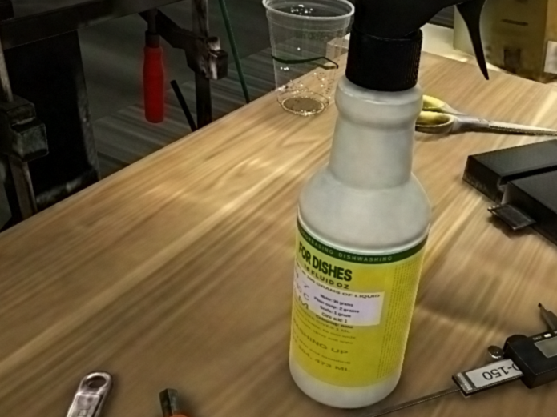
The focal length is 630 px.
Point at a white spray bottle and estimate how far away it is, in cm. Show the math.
Location: (334, 341)
Edge pixels: (295, 236), (425, 250)
Size in the image = sqrt((425 - 295)^2 + (250 - 236)^2) = 131 px
Real size ≈ 6.6 cm
Distance from the camera = focal length * real size / size in the image = 630 * 6.6 / 131 = 31.7 cm
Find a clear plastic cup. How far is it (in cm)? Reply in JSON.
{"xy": [322, 18], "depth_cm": 61.1}
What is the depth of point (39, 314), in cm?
40.6
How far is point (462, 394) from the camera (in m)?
0.39
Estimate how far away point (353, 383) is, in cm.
35.6
